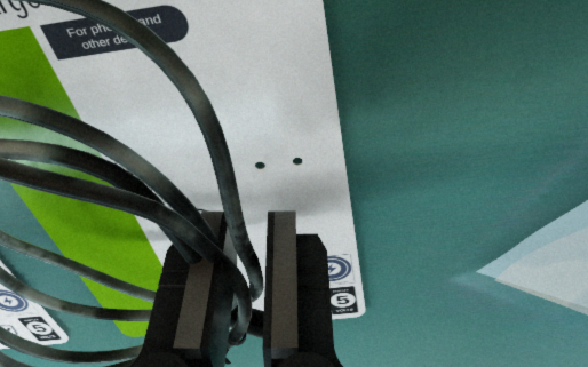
Input: distance camera the coiled cable at (192, 245)
[cm] Round it.
Output: 10
Input: Between the point at (459, 100) and the point at (23, 220), which is nearer the lens?
Output: point at (459, 100)
Input: Which of the point at (180, 141) and the point at (391, 29) is at the front, depth-wise?
Output: point at (391, 29)
Input: ok so the point at (561, 71) and the point at (460, 300), which one is further away from the camera in this shot
Output: point at (460, 300)
Input: What's the camera's distance to the point at (86, 60), in cm? Round it.
Output: 13
